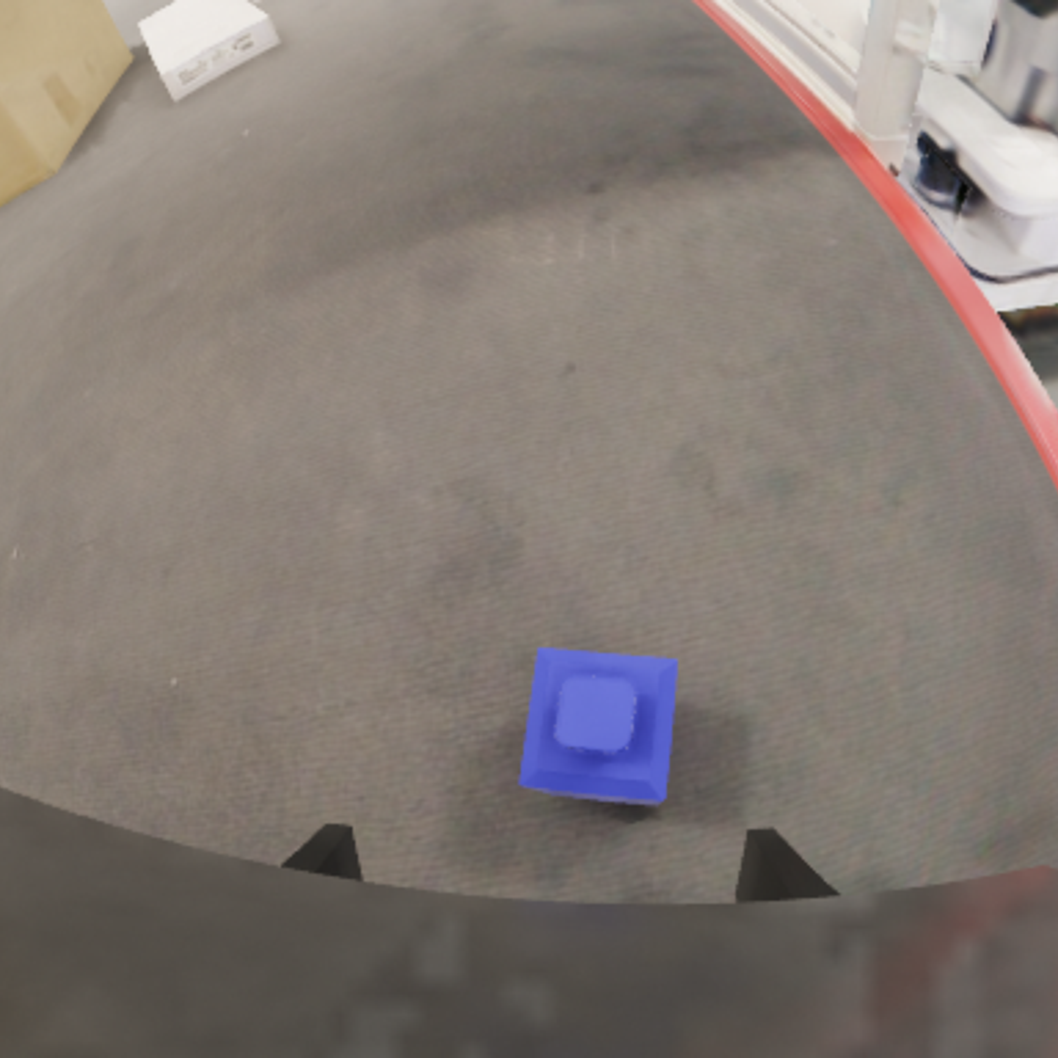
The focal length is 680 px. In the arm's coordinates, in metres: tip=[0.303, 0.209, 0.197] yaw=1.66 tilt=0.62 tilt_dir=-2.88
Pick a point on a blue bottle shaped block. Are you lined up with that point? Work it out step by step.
Blue bottle shaped block: pixel (588, 701)
Spot straight below the gripper: (591, 850)
Offset right in the image ≈ 0.006 m
Offset up in the image ≈ 0.047 m
Image right, in the arm's axes = (cos(yaw), sin(yaw)) = (cos(1.66), sin(1.66)) = (-0.089, 0.996)
Image up, in the arm's axes = (-sin(yaw), cos(yaw)) = (-0.996, -0.089)
Move = offset right × image right + offset up × image up = 0.006 × (-0.089, 0.996) + 0.047 × (-0.996, -0.089) = (-0.047, 0.002) m
Goal = tip + move = (0.303, 0.209) + (-0.047, 0.002) = (0.256, 0.211) m
Distance to move = √((-0.047)² + 0.002²) = 0.047 m
Lined up (within 0.02 m)? 0.047 ≥ 0.02, so no
